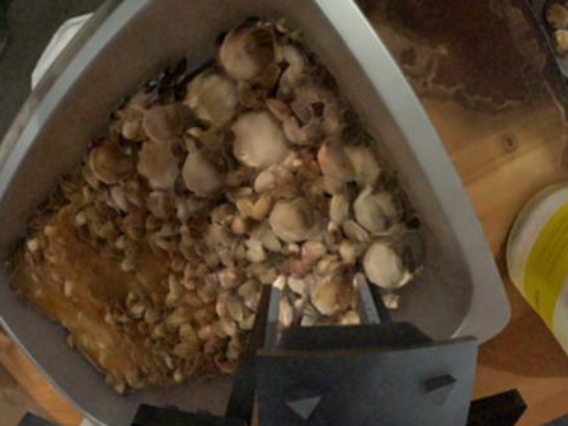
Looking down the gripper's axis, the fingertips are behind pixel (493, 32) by 0.172 meters.
